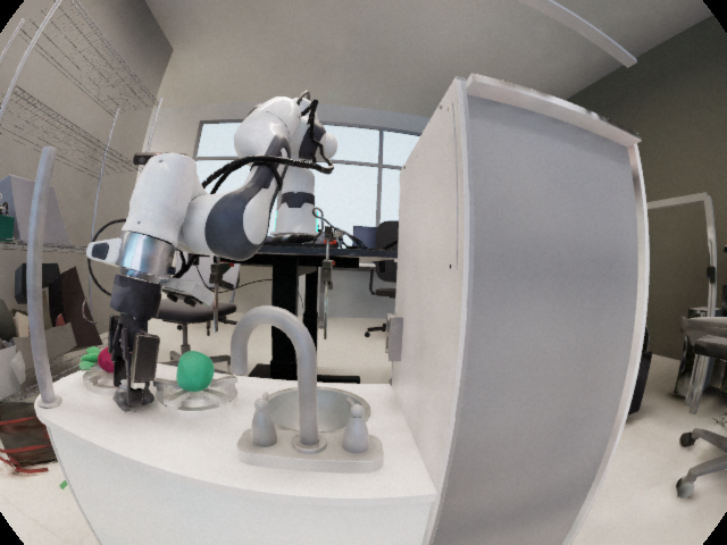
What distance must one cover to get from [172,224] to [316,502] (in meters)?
0.369

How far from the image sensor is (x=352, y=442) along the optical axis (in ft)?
0.894

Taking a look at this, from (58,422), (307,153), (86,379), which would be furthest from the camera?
(307,153)

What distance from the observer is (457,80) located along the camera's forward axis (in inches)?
8.62

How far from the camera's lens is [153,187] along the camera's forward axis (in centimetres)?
31.2

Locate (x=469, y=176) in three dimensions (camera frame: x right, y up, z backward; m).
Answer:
(0.084, 0.076, -0.220)

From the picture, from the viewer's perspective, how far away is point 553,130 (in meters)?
0.239

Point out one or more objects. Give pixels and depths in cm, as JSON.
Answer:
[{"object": "grey tap spout", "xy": [308, 377], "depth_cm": 27.3}, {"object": "tap knob", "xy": [261, 432], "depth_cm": 26.7}, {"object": "pink plush beet", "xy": [86, 361], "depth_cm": 33.0}, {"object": "green toy", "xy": [197, 379], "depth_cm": 35.1}]

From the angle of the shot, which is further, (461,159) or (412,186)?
(412,186)

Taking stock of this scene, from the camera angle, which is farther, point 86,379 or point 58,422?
point 86,379

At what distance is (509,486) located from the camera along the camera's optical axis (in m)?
0.240

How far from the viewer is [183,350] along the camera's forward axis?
129.7 centimetres

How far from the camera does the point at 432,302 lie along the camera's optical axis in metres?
0.299

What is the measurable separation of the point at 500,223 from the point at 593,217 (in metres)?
0.122

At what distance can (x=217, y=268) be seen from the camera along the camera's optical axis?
627 millimetres

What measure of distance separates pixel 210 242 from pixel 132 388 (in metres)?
0.229

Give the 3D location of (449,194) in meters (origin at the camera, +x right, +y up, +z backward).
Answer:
(0.076, 0.069, -0.254)

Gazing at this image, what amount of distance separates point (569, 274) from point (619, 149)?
0.187 meters
